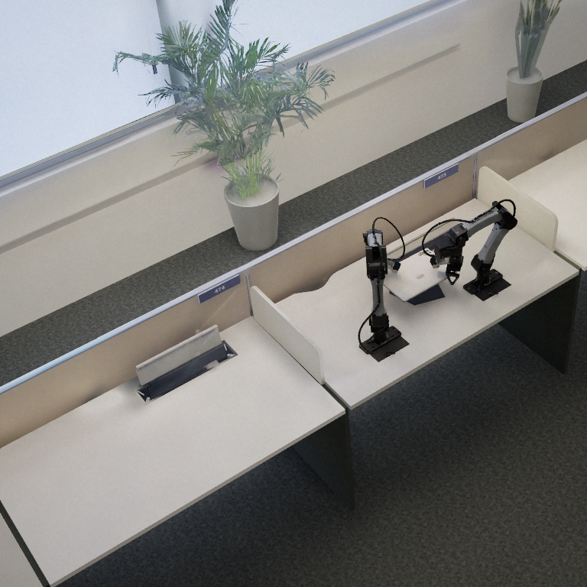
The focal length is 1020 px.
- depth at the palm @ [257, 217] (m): 6.11
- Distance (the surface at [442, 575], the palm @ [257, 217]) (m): 2.49
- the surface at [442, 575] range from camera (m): 4.54
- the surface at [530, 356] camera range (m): 5.48
